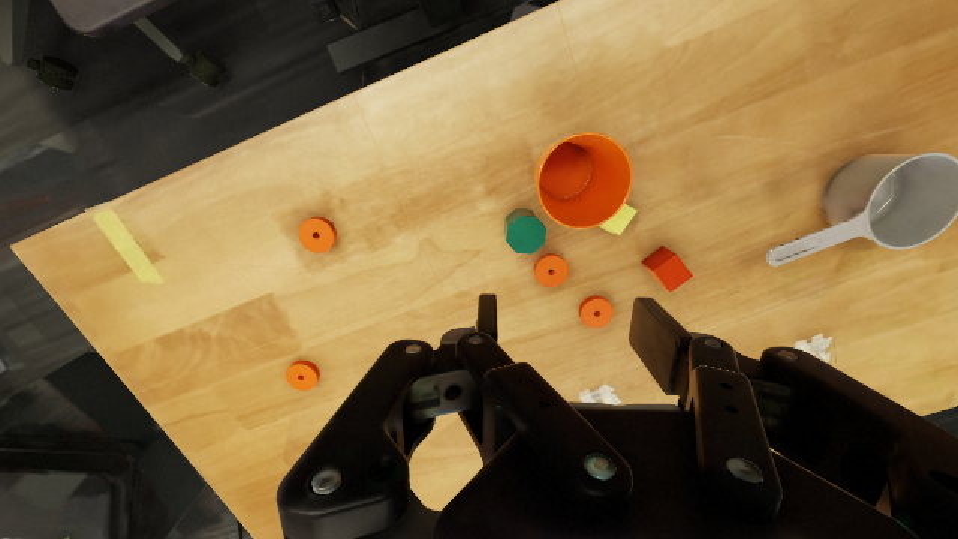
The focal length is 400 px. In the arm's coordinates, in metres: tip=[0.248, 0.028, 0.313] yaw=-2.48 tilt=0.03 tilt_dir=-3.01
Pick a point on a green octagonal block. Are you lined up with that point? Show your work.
Green octagonal block: at (529, 240)
Going straight down, the gripper lands at: (511, 203)
Gap right in the image ≈ 0.015 m
Gap up in the image ≈ -0.029 m
Image right, in the arm's axes = (cos(yaw), sin(yaw)) = (cos(-2.48), sin(-2.48)) = (-0.789, -0.614)
Image up, in the arm's axes = (-sin(yaw), cos(yaw)) = (0.614, -0.789)
Move = gap right * image right + gap up * image up = 0.015 * (-0.789, -0.614) + (-0.029) * (0.614, -0.789) = (-0.030, 0.014) m
New position = tip + move = (0.248, 0.028) + (-0.030, 0.014) = (0.218, 0.042) m
Length of the move = sqrt((-0.030)^2 + 0.014^2) = 0.033 m
Lined up (within 0.02 m)? 0.033 >= 0.02, so no
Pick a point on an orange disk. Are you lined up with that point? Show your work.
Orange disk: at (587, 307)
Going straight down, the gripper lands at: (511, 203)
Gap right in the image ≈ 0.088 m
Gap up in the image ≈ -0.114 m
Image right, in the arm's axes = (cos(yaw), sin(yaw)) = (cos(-2.48), sin(-2.48)) = (-0.789, -0.614)
Image up, in the arm's axes = (-sin(yaw), cos(yaw)) = (0.614, -0.789)
Move = gap right * image right + gap up * image up = 0.088 * (-0.789, -0.614) + (-0.114) * (0.614, -0.789) = (-0.139, 0.036) m
New position = tip + move = (0.248, 0.028) + (-0.139, 0.036) = (0.109, 0.064) m
Length of the move = sqrt((-0.139)^2 + 0.036^2) = 0.144 m
Lined up (within 0.02 m)? 0.144 >= 0.02, so no
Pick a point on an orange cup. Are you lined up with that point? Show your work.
Orange cup: at (593, 181)
Going straight down, the gripper lands at: (511, 203)
Gap right in the image ≈ 0.078 m
Gap up in the image ≈ 0.024 m
Image right, in the arm's axes = (cos(yaw), sin(yaw)) = (cos(-2.48), sin(-2.48)) = (-0.789, -0.614)
Image up, in the arm's axes = (-sin(yaw), cos(yaw)) = (0.614, -0.789)
Move = gap right * image right + gap up * image up = 0.078 * (-0.789, -0.614) + 0.024 * (0.614, -0.789) = (-0.047, -0.067) m
New position = tip + move = (0.248, 0.028) + (-0.047, -0.067) = (0.201, -0.039) m
Length of the move = sqrt((-0.047)^2 + (-0.067)^2) = 0.082 m
Lined up (within 0.02 m)? 0.082 >= 0.02, so no
